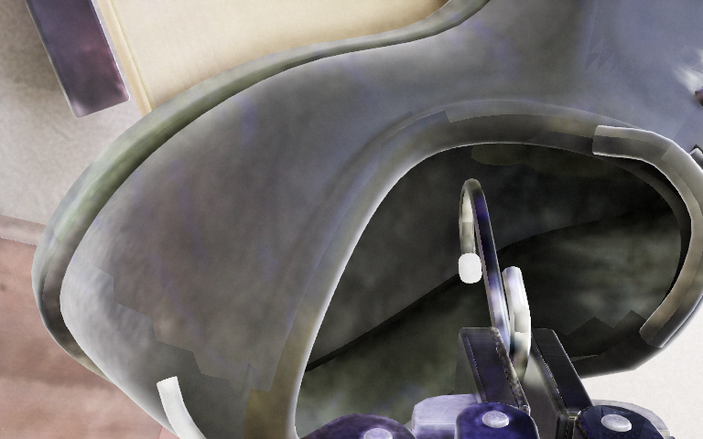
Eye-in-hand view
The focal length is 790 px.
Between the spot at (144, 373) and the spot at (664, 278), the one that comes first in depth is the spot at (144, 373).
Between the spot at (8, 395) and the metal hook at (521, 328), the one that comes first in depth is the metal hook at (521, 328).
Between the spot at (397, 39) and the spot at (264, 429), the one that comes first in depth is the spot at (264, 429).
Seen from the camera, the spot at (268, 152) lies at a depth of 18.4 cm.
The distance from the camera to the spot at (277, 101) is 19.7 cm.
